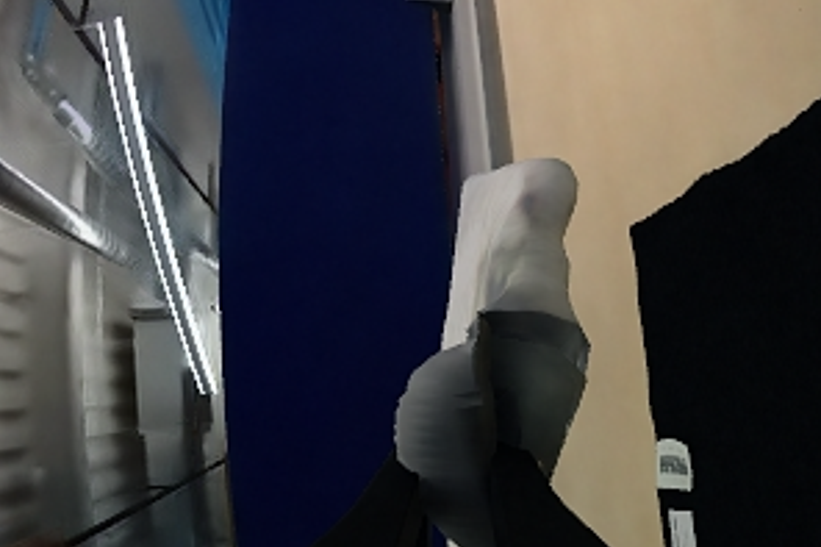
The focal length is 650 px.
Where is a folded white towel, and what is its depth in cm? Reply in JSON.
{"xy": [531, 317], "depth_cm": 8.8}
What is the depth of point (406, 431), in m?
0.089
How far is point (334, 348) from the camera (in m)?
0.803
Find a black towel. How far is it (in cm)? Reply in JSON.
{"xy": [786, 470], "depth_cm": 29.9}
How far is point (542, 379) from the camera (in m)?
0.089
